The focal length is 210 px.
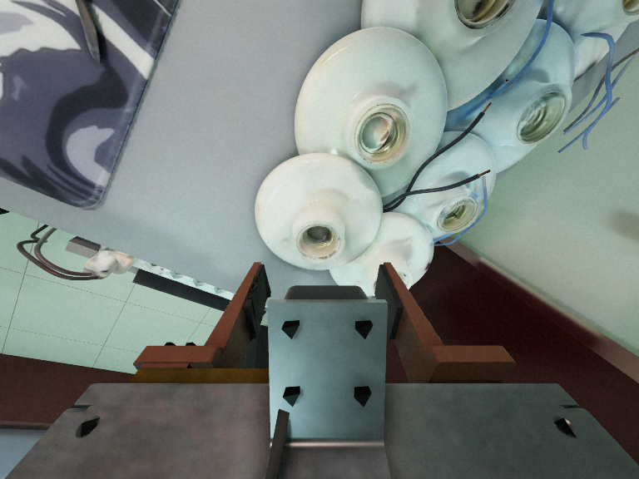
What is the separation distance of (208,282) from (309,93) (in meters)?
0.238

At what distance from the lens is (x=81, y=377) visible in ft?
3.925

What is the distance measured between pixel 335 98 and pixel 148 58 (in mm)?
144

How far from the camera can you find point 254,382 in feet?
0.220

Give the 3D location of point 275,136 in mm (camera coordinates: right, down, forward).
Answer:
(-42, -99, 200)

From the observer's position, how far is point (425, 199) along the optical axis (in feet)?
0.745

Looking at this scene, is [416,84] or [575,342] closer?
[416,84]

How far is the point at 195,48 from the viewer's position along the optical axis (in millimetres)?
160

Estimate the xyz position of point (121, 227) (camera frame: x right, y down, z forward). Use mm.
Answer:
(-201, -12, 212)

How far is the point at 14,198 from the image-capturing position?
183 millimetres

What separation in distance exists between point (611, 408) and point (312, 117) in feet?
3.133

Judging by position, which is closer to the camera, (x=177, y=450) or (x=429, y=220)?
(x=177, y=450)

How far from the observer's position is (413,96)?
17.4 centimetres

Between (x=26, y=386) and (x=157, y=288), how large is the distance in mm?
1606

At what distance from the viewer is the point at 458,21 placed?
13.7cm

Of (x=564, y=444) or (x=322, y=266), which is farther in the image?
(x=322, y=266)

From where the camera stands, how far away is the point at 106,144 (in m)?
0.175
